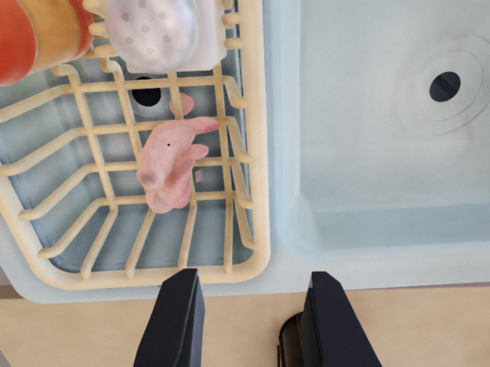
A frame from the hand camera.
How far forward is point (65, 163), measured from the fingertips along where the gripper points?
About 9.6 cm.
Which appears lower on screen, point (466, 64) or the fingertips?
The fingertips.
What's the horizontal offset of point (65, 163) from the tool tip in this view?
Left 11.4 cm.
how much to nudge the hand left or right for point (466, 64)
Right 12.6 cm.
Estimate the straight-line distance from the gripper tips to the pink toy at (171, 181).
About 9.5 cm.
